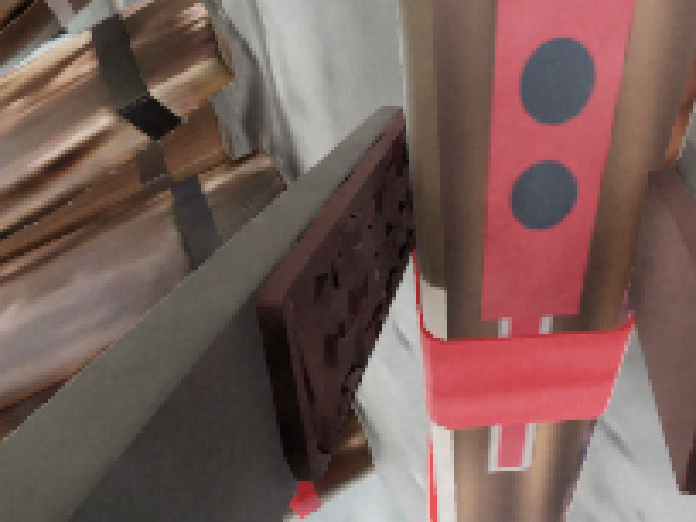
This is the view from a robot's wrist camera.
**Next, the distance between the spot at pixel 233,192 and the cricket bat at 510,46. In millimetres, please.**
approximately 400 millimetres

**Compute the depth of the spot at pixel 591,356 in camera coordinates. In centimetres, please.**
approximately 7.8 centimetres

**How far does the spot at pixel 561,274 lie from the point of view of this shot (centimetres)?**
approximately 7.1 centimetres

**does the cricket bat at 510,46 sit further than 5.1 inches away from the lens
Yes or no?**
no

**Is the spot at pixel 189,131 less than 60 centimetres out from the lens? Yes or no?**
yes

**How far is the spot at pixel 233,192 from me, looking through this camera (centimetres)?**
approximately 44.6 centimetres

